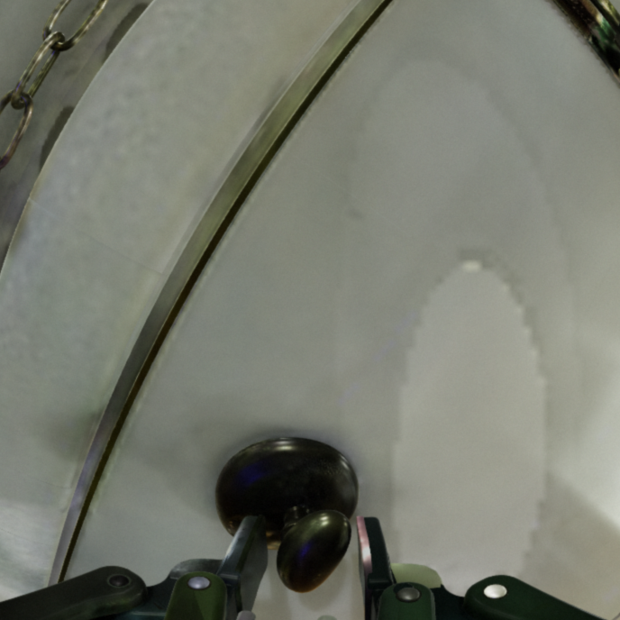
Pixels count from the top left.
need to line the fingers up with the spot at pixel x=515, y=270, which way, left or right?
Pretty sure it's right.

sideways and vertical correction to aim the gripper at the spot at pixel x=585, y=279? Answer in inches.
Move 4.4 inches to the right and 3.6 inches up to align with the spot at pixel x=585, y=279.

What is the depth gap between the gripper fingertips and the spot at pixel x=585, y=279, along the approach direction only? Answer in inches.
Roughly 0.6 inches.

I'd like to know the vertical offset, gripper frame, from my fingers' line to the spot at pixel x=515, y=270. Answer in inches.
Nudge it 3.6 inches up.

